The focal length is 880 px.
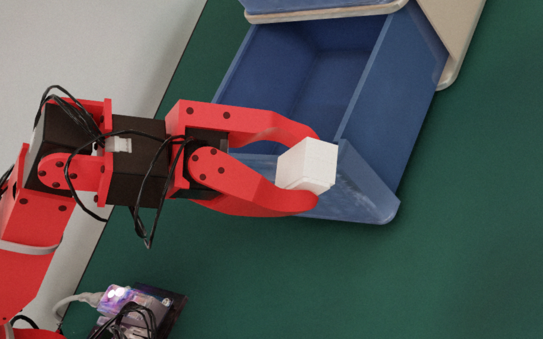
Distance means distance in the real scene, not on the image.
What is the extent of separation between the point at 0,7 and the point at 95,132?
0.321m

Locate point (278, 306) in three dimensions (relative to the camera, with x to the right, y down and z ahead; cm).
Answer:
(0.5, 8.5, 54.1)

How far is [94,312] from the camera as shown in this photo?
0.634m

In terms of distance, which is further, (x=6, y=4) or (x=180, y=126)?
(x=6, y=4)

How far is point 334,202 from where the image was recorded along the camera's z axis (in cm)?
52.3

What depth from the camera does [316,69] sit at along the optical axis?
2.083 ft

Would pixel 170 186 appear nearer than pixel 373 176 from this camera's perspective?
Yes

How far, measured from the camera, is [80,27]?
2.274 ft

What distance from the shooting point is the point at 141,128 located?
0.370 m

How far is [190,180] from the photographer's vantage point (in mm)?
368

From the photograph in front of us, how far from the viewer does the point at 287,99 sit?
62.0 cm

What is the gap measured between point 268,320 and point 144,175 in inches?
8.41

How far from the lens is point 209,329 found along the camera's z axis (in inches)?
22.16

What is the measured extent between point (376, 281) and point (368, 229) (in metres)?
0.038

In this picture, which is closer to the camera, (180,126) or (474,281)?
(180,126)

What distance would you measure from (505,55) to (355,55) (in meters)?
0.112

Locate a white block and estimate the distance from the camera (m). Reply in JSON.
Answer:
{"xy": [295, 166], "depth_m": 0.392}

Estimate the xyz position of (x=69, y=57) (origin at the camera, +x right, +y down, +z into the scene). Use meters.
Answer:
(-0.156, -0.087, 0.682)
